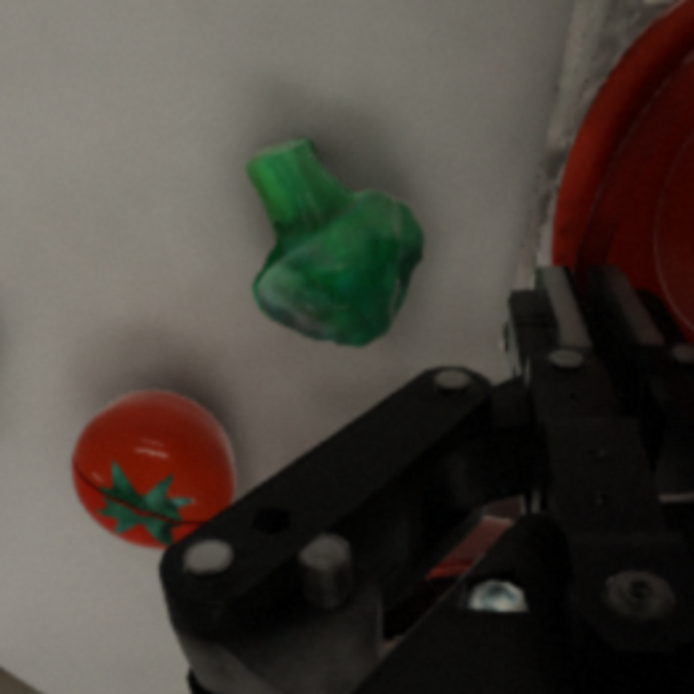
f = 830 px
Estimate the distance that separates the red tomato near (99, 511) and the spot at (269, 115). Answer in mm.
Answer:
146 mm
Estimate the distance that separates the spot at (203, 280) and the spot at (176, 320). Answer in mm.
Answer:
19 mm
Estimate the distance that separates the spot at (97, 339) and the spot at (453, 421). Answer in mm.
Answer:
210 mm
Estimate the distance that separates the spot at (658, 389) and the spot at (168, 299). Answer in mm.
Answer:
198 mm
